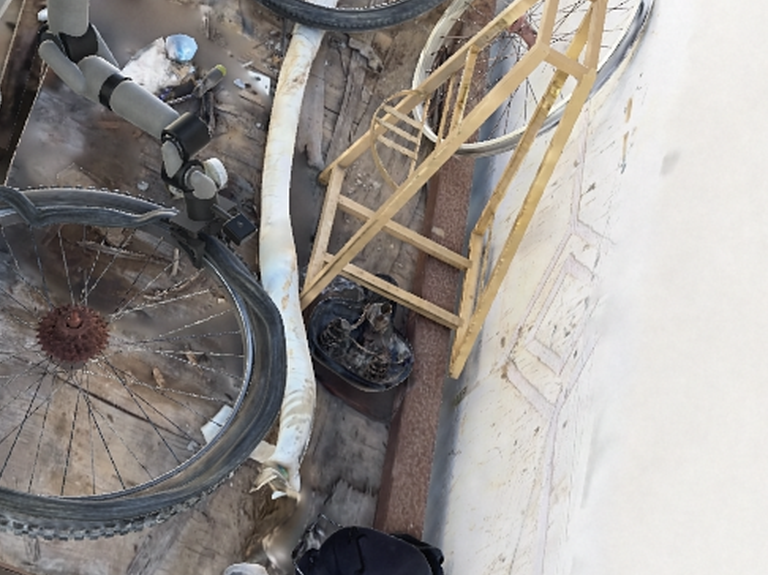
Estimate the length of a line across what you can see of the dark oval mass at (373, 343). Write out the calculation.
True size ≈ 21.5 cm
Opposite edges: (311, 313), (413, 362)
Apparent size = √((413 − 311)² + (362 − 313)²) = 113 px
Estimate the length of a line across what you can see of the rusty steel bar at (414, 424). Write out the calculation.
True size ≈ 8.8 cm
Opposite edges: (390, 421), (437, 428)
Apparent size = √((437 − 390)² + (428 − 421)²) = 48 px
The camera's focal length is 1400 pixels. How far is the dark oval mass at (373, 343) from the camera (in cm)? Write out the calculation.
Depth = focal length × true size ÷ apparent size = 1400 × 21.5 ÷ 113 = 266.4 cm
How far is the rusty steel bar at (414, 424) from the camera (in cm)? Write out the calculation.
Depth = focal length × true size ÷ apparent size = 1400 × 8.8 ÷ 48 = 256.7 cm
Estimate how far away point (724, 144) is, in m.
2.23
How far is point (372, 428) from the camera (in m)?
2.60
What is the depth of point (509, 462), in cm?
243.9
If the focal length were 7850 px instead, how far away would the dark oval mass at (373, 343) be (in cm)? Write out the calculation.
Depth = focal length × true size ÷ apparent size = 7850 × 21.5 ÷ 113 = 1493.6 cm
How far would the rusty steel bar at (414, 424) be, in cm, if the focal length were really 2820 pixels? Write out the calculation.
Depth = focal length × true size ÷ apparent size = 2820 × 8.8 ÷ 48 = 517.0 cm
